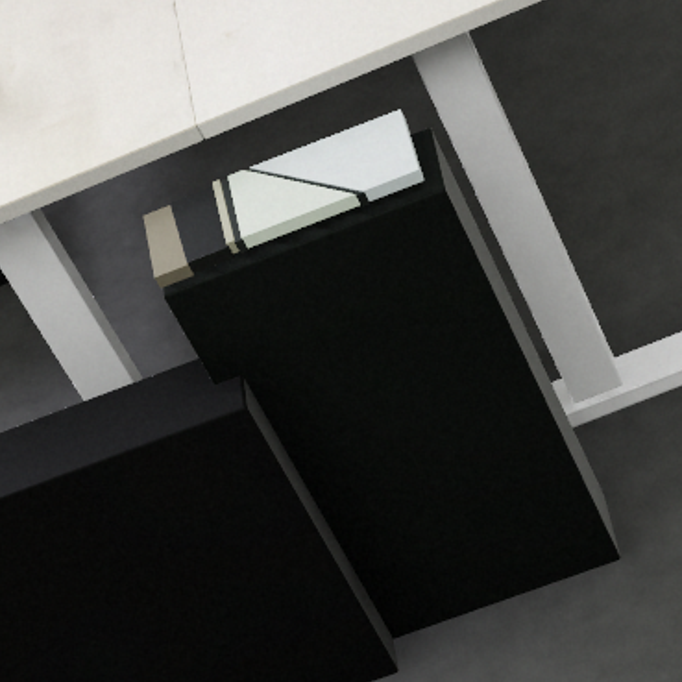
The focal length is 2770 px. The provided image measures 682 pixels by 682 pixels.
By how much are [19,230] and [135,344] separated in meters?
0.812

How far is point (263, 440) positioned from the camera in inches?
126.27

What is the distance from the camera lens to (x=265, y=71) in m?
3.197

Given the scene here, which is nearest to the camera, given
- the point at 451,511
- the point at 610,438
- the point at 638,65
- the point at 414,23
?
the point at 414,23

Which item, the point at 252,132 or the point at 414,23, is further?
the point at 252,132

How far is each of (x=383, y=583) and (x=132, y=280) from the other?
0.968 metres

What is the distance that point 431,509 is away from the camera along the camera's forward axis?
11.115ft

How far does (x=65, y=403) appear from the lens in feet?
13.488

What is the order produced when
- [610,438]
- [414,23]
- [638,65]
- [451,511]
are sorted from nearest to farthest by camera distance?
[414,23] → [451,511] → [610,438] → [638,65]

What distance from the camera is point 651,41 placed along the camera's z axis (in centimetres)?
419.5

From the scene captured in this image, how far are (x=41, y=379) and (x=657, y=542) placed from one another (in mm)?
1109

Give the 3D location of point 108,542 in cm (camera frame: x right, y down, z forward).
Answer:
(-27.6, 23.9, 328.5)

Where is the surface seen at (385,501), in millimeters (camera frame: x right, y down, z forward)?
(54, 195, 3371)

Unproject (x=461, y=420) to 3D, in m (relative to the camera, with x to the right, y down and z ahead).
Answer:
(0.142, 0.094, 3.298)

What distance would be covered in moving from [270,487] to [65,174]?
1.434 feet

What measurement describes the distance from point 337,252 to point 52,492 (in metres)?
0.445

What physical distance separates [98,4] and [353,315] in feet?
1.847

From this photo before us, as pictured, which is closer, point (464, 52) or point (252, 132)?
point (464, 52)

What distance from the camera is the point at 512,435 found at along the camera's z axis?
10.901 ft

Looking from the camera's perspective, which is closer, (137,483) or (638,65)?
(137,483)

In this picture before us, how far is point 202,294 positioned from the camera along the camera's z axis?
3.129 m

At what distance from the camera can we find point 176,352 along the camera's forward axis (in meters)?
4.099

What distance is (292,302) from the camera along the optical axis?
10.338 ft
